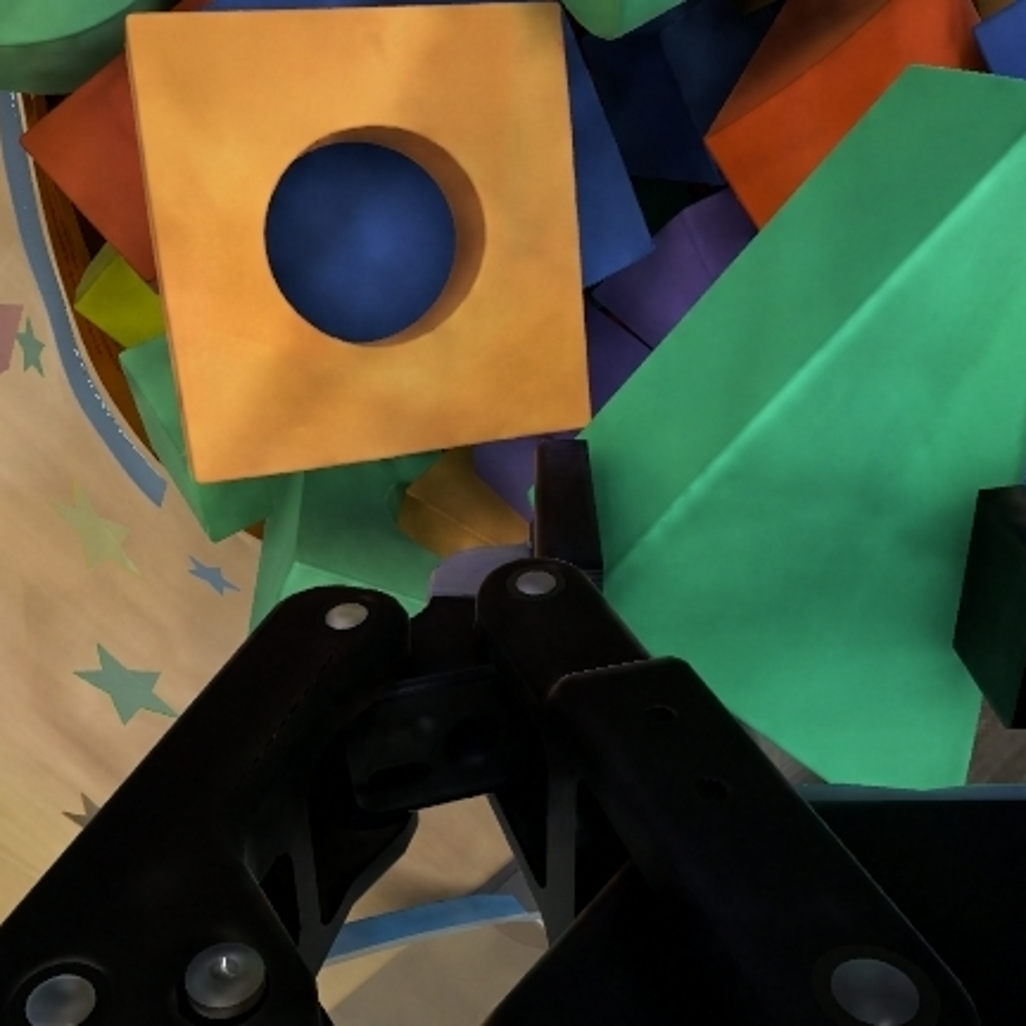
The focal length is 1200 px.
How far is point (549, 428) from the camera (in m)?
0.223
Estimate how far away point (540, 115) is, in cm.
21.3
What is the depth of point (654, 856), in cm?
8.3
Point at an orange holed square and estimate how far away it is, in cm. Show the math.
Location: (428, 84)
Edge pixels: (341, 7), (380, 458)
Span in the image = √((380 − 341)² + (458 − 7)²) = 453 px
Actual span ≈ 7.6 cm
Depth = focal length × actual span / span in the image = 1200 × 7.6 / 453 = 20.1 cm
